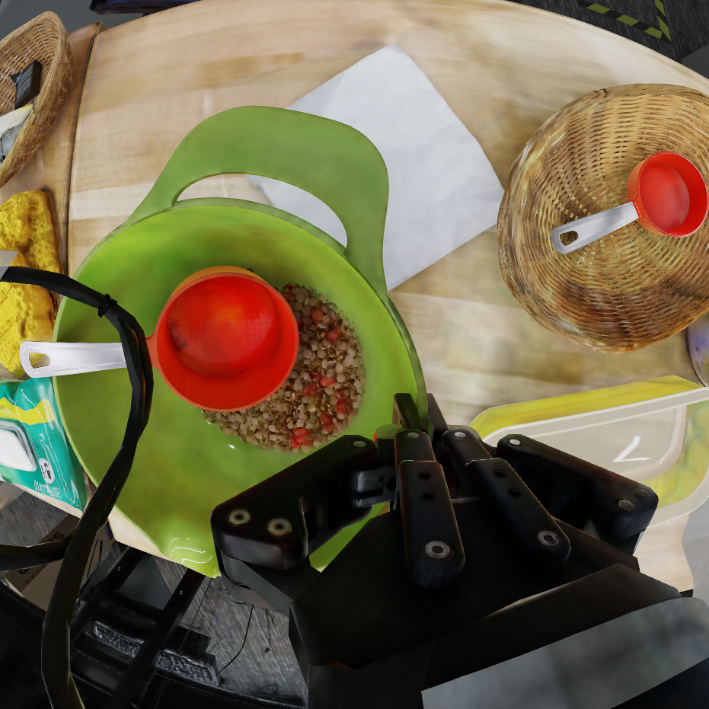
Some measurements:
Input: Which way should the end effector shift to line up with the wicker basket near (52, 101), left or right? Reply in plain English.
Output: Left!
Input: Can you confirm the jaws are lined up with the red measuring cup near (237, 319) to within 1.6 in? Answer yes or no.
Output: no
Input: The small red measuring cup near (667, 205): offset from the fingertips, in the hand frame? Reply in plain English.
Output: It's 8.5 in to the right, 5.0 in up and 2.8 in forward.
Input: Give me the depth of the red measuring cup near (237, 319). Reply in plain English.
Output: It's 8.3 in away.
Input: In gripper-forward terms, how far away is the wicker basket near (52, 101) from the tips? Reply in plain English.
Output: Close to 5.1 in.
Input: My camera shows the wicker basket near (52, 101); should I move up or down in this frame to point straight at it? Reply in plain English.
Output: In the picture, up.
